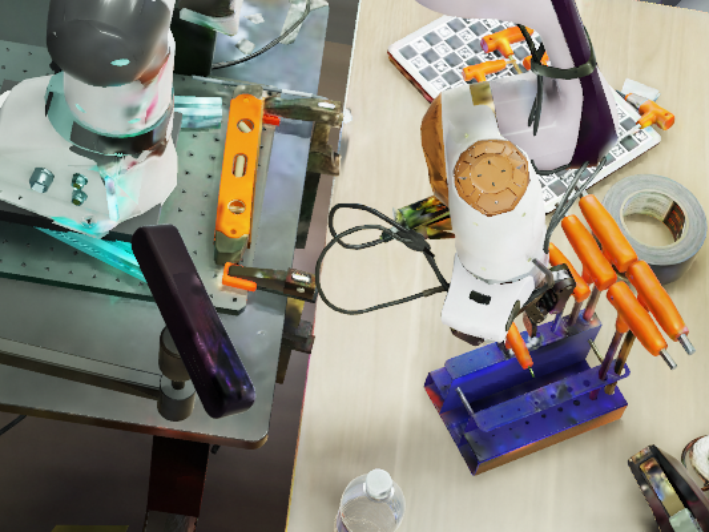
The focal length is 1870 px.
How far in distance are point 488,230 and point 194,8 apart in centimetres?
53.7

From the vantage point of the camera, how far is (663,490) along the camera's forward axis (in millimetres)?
2015

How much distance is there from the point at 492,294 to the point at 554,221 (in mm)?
101

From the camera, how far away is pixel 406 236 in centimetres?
176.8

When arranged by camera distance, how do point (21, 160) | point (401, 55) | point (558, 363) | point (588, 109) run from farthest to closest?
1. point (401, 55)
2. point (558, 363)
3. point (21, 160)
4. point (588, 109)

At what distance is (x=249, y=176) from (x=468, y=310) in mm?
389

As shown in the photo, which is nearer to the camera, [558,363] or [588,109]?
[588,109]

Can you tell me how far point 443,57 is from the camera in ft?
7.648

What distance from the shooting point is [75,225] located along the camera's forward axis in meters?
1.978

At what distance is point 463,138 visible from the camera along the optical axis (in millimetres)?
1699

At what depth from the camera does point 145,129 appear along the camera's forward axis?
6.229ft

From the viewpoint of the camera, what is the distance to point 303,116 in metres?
2.129

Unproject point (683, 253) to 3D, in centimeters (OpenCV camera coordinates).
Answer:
(38.2, -1.5, 218.2)

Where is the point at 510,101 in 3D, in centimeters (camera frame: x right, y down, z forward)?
(14.4, -15.2, 172.9)

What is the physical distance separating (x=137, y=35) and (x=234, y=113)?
0.431m

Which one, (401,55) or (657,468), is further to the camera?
(401,55)

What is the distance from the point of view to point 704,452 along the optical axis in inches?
82.23
